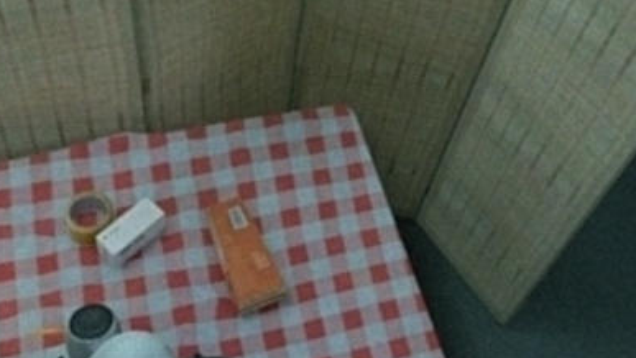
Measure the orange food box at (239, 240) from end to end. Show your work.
True size ≈ 24.5 cm
Opposite edges: (225, 200), (263, 305)
Size in the image = √((263 − 225)² + (305 − 200)²) = 112 px
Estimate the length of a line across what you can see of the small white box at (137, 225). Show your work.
True size ≈ 15.2 cm
Opposite edges: (102, 255), (159, 208)
Size in the image = √((159 − 102)² + (255 − 208)²) = 74 px
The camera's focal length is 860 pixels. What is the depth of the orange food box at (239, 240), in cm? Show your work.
Distance from the camera = focal length × true size ÷ size in the image = 860 × 24.5 ÷ 112 = 188.1 cm
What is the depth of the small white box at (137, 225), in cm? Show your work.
Distance from the camera = focal length × true size ÷ size in the image = 860 × 15.2 ÷ 74 = 176.6 cm
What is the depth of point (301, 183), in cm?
202.2
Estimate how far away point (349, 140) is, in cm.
211.8
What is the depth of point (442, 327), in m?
2.671
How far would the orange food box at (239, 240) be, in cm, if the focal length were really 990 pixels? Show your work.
Distance from the camera = focal length × true size ÷ size in the image = 990 × 24.5 ÷ 112 = 216.6 cm
